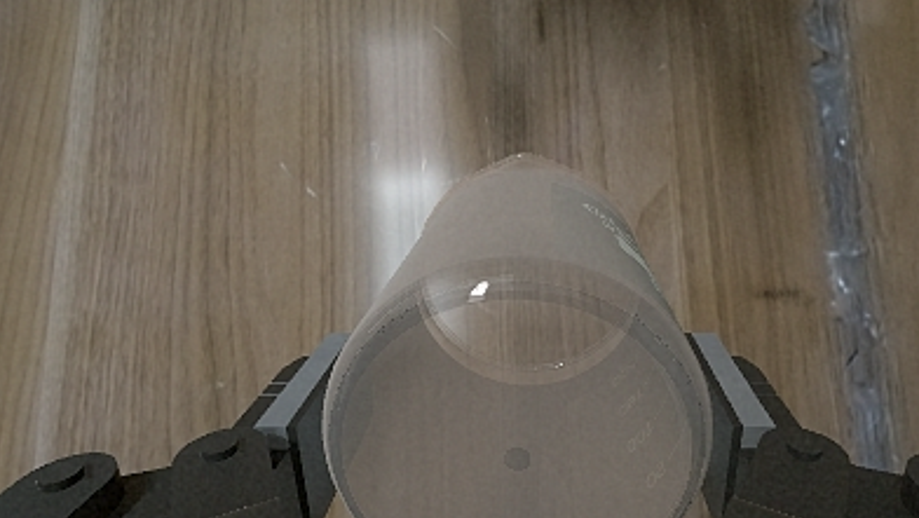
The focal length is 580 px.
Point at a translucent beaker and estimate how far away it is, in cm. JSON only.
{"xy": [500, 484], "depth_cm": 10.1}
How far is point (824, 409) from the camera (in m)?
0.252
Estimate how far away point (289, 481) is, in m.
0.092
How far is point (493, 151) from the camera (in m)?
0.269
